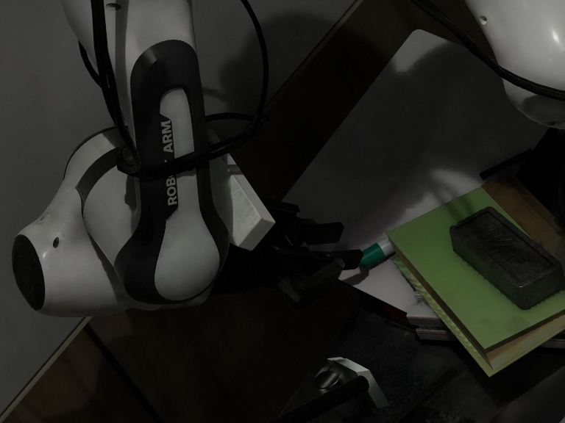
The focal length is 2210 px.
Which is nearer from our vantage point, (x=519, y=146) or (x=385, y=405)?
(x=385, y=405)

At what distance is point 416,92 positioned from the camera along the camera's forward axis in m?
2.293

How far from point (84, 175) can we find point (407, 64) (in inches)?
20.23

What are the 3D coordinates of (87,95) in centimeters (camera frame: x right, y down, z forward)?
(-19.9, -12.0, 226.5)

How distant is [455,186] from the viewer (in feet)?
7.264

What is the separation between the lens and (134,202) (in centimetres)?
187.6

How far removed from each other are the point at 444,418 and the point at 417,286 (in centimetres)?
13.4

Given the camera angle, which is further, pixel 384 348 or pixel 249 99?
pixel 249 99

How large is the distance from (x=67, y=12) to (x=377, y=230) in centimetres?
52.8

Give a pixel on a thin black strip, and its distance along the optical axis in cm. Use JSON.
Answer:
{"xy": [515, 159], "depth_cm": 220.9}

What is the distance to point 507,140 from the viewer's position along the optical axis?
2.230m

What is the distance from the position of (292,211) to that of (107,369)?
0.371 meters

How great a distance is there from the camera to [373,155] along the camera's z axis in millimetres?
2260

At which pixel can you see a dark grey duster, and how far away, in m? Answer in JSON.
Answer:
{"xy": [474, 237], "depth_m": 2.077}

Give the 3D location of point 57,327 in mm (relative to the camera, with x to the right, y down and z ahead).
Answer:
(-237, 123, 2331)

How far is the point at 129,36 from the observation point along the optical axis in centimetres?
176.0

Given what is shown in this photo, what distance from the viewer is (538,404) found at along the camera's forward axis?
2.056 metres

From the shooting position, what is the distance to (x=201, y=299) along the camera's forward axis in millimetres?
2033

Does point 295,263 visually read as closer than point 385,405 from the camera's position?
No
